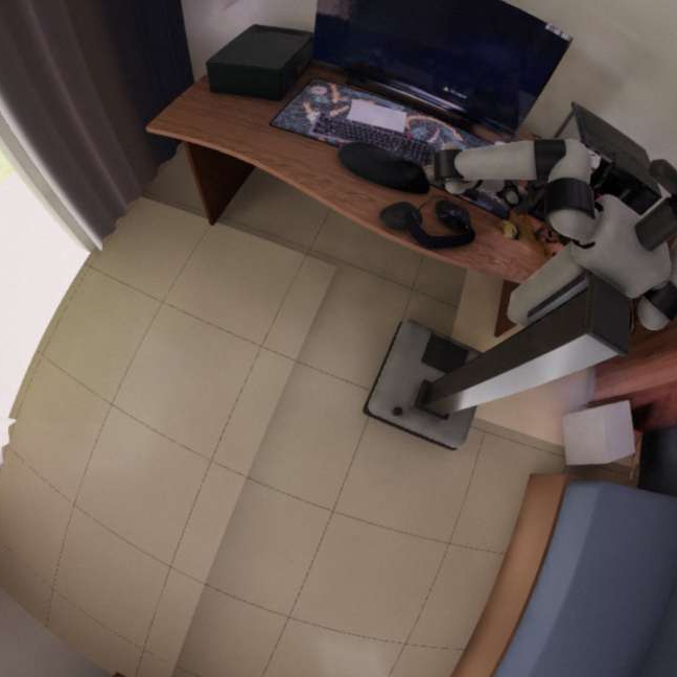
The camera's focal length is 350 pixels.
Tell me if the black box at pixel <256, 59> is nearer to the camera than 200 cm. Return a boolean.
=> true
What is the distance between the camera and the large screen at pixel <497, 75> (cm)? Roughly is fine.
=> 96 cm
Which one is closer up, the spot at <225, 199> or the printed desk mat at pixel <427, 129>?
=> the printed desk mat at pixel <427, 129>
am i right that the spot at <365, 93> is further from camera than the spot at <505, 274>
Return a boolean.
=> true
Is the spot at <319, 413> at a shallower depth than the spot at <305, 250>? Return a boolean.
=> true
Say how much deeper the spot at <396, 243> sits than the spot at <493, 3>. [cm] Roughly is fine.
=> 123 cm
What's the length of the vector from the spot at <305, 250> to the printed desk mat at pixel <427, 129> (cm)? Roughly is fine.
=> 94 cm
